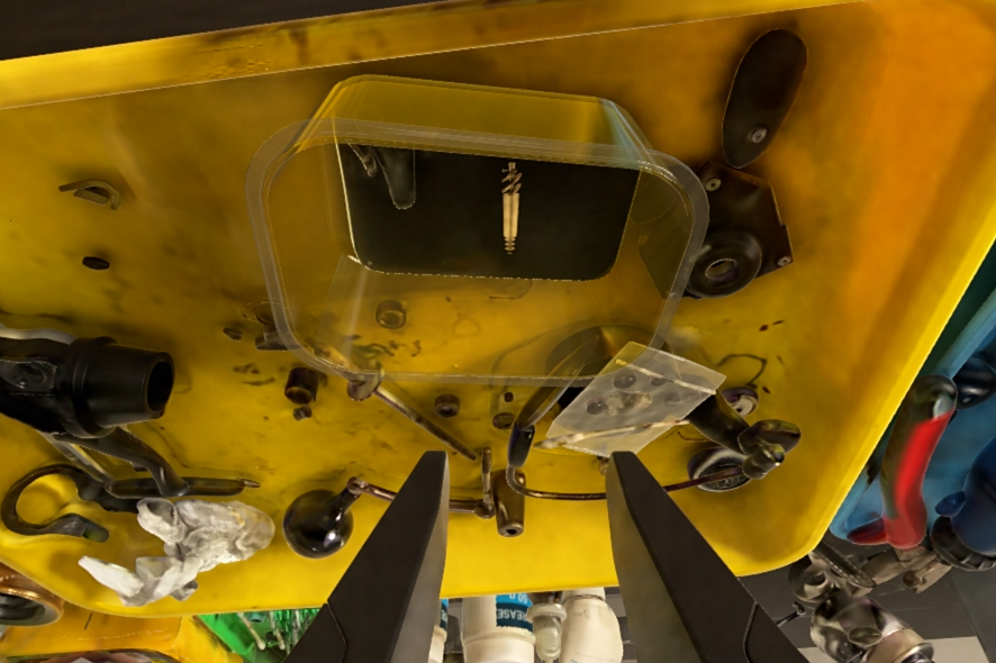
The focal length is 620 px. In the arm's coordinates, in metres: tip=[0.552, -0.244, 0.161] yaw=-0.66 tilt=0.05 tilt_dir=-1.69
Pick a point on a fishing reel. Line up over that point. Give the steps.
Fishing reel: at (885, 648)
Where the gripper would land: (508, 180)
Offset right in the picture ≈ 0.206 m
Offset up in the picture ≈ -0.263 m
Picture right, in the arm's axes = (cos(yaw), sin(yaw)) = (cos(-0.66), sin(-0.66)) = (0.790, -0.613)
Picture up, in the arm's axes = (-sin(yaw), cos(yaw)) = (0.613, 0.790)
Move = offset right × picture right + offset up × picture up = 0.206 × (0.790, -0.613) + (-0.263) × (0.613, 0.790) = (0.002, -0.334) m
New position = tip + move = (0.552, -0.244) + (0.002, -0.334) = (0.554, -0.578) m
Length of the move = √(0.002² + (-0.334)²) = 0.334 m
Lined up already (within 0.02 m)? 0.334 ≥ 0.02, so no
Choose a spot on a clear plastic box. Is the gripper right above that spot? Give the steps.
Clear plastic box: at (409, 281)
Where the gripper would land: (508, 180)
Offset right in the picture ≈ -0.033 m
Offset up in the picture ≈ -0.039 m
Picture right, in the arm's axes = (cos(yaw), sin(yaw)) = (cos(-0.66), sin(-0.66)) = (0.790, -0.613)
Picture up, in the arm's axes = (-sin(yaw), cos(yaw)) = (0.613, 0.790)
Move = offset right × picture right + offset up × picture up = -0.033 × (0.790, -0.613) + (-0.039) × (0.613, 0.790) = (-0.050, -0.011) m
New position = tip + move = (0.552, -0.244) + (-0.050, -0.011) = (0.502, -0.255) m
Length of the move = √((-0.050)² + (-0.011)²) = 0.051 m
Lined up (within 0.02 m)? 0.051 ≥ 0.02, so no
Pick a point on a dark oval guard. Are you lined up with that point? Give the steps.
Dark oval guard: at (771, 66)
Where the gripper would land: (508, 180)
Offset right in the picture ≈ 0.067 m
Offset up in the picture ≈ 0.032 m
Picture right, in the arm's axes = (cos(yaw), sin(yaw)) = (cos(-0.66), sin(-0.66)) = (0.790, -0.613)
Picture up, in the arm's axes = (-sin(yaw), cos(yaw)) = (0.613, 0.790)
Move = offset right × picture right + offset up × picture up = 0.067 × (0.790, -0.613) + 0.032 × (0.613, 0.790) = (0.073, -0.016) m
New position = tip + move = (0.552, -0.244) + (0.073, -0.016) = (0.625, -0.260) m
Length of the move = √(0.073² + (-0.016)²) = 0.075 m
Lined up (within 0.02 m)? 0.075 ≥ 0.02, so no
